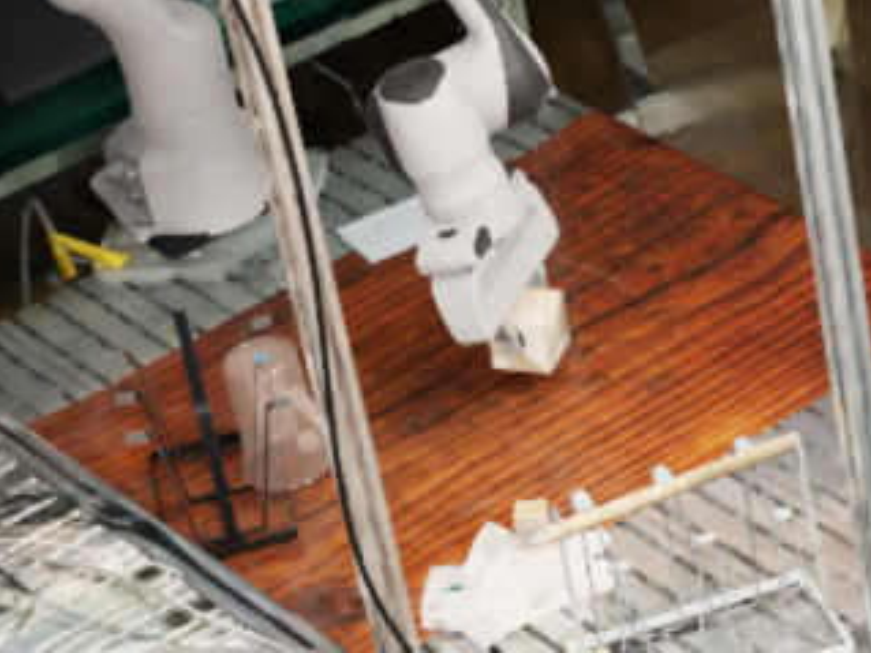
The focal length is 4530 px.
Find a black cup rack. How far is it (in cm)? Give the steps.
Pixel: (233, 536)
Endpoints: (181, 312), (243, 551)
Size in the image = √((243 − 181)² + (551 − 312)²) = 247 px
True size ≈ 24.7 cm
Depth = focal length × true size ÷ size in the image = 4530 × 24.7 ÷ 247 = 453.0 cm
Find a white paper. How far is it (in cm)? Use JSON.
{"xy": [457, 594], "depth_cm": 421.1}
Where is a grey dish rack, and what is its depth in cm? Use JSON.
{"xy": [741, 460], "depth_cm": 397.7}
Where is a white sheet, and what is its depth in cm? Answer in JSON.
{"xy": [394, 228], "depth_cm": 480.4}
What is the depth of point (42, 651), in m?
4.149
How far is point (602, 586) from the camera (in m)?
4.186
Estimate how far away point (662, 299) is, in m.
4.596
